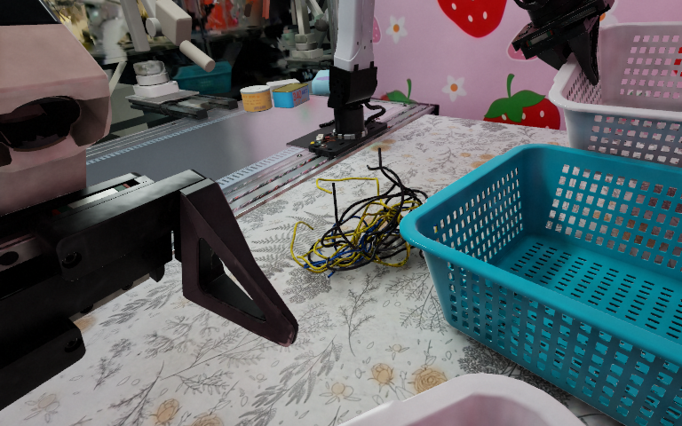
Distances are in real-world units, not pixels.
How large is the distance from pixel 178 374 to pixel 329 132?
2.061 ft

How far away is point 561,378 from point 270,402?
220mm

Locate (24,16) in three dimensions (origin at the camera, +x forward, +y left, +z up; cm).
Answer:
(9.7, 7.9, 4.9)

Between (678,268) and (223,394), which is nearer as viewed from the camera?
(223,394)

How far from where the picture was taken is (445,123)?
34.93 inches

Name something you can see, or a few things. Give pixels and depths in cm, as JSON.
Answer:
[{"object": "round container", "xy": [255, 95], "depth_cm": 104.9}, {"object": "teal plastic basket", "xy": [535, 204], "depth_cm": 46.2}, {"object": "black cable", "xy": [359, 202], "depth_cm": 43.2}, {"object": "rectangular tin", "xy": [295, 90], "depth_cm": 107.8}]

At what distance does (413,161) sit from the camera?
71.1cm

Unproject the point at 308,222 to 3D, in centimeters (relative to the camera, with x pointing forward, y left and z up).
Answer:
(54.6, 4.5, -1.3)

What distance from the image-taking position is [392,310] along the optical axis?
385mm

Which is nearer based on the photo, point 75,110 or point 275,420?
point 75,110

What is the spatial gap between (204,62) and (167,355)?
2.856 feet

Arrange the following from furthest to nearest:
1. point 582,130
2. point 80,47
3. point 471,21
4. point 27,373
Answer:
point 471,21, point 582,130, point 27,373, point 80,47

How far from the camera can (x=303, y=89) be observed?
1.111m

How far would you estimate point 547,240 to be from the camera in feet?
1.512

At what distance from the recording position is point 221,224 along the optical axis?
0.568 feet

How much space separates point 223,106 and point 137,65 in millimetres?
315

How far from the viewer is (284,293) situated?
419 millimetres

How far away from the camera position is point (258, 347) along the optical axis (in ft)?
1.168
